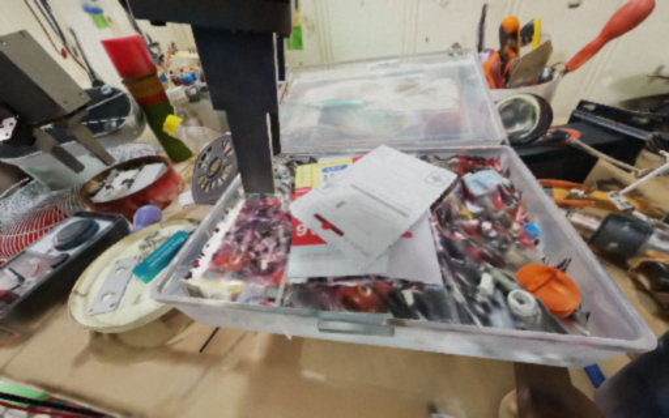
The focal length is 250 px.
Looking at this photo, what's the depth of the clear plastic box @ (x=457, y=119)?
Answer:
Roughly 26.2 centimeters.
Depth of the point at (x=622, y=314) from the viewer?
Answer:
11.1 centimeters from the camera.
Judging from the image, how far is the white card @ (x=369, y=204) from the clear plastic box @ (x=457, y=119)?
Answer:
They're about 16.1 centimeters apart.
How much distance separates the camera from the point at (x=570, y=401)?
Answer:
About 14.2 centimeters.
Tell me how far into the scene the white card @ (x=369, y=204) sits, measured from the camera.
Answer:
18.1 centimeters or so.
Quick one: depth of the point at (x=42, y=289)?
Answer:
28.4 centimeters or so.
